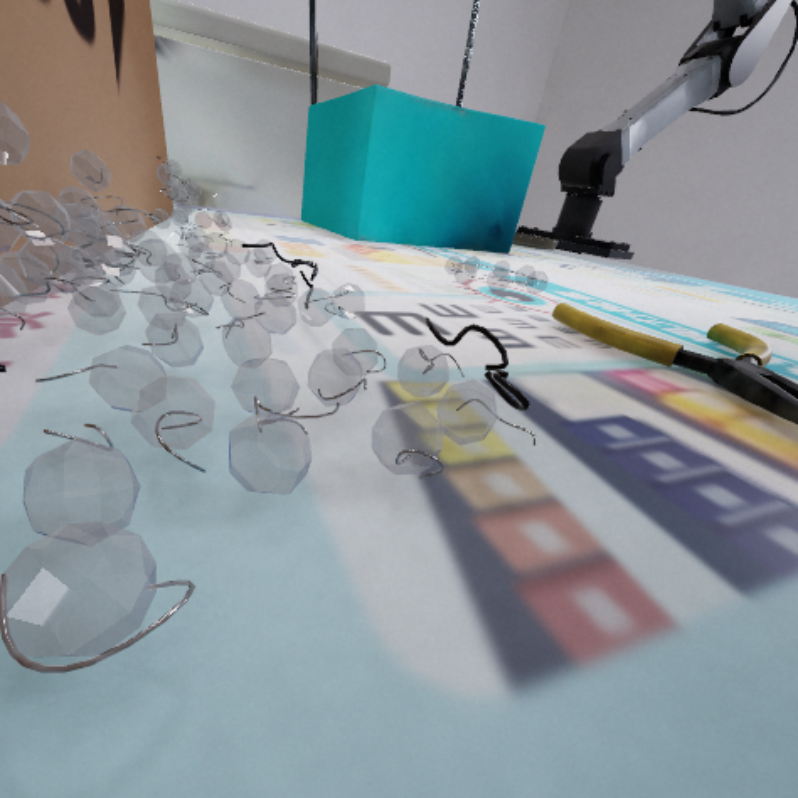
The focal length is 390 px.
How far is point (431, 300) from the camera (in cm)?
19.9
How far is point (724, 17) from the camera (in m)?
0.629
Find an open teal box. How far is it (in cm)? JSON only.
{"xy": [462, 174], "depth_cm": 38.4}
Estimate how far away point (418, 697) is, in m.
0.040
